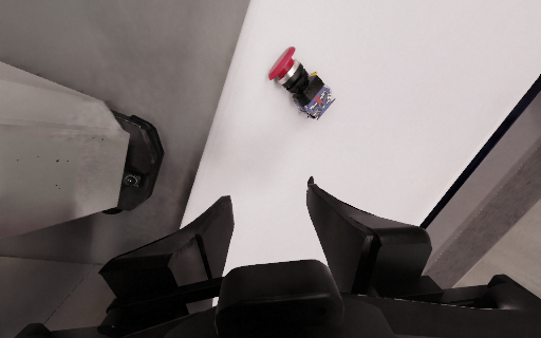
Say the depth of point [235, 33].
76.2 centimetres.
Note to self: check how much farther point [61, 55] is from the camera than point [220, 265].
58.1 centimetres.
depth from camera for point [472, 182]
31.5 centimetres.
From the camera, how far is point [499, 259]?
28.4 centimetres.
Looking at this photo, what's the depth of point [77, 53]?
67.7 centimetres.
